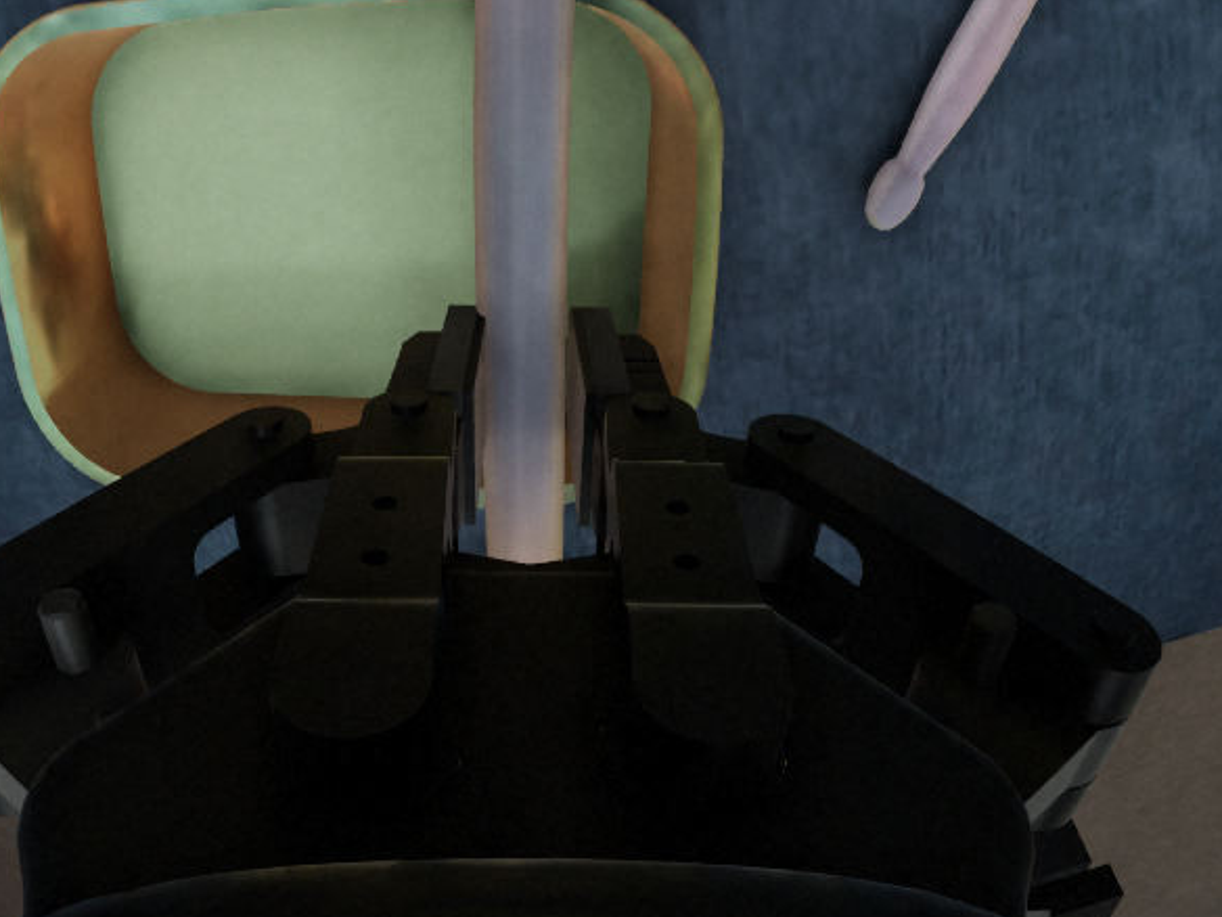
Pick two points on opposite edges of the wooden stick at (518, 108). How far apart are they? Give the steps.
Actual size: about 1.5 cm
Edge pixels: (473, 108), (570, 110)
Apparent size = sqrt((570 - 473)^2 + (110 - 108)^2) = 97 px
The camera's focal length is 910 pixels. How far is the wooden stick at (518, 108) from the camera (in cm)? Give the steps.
Distance from the camera = focal length * actual size / apparent size = 910 * 1.5 / 97 = 14.1 cm
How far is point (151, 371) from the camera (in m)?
0.256
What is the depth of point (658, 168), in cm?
21.7
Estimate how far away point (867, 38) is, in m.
0.214
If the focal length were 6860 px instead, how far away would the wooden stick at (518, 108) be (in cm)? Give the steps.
Distance from the camera = focal length * actual size / apparent size = 6860 * 1.5 / 97 = 106.1 cm
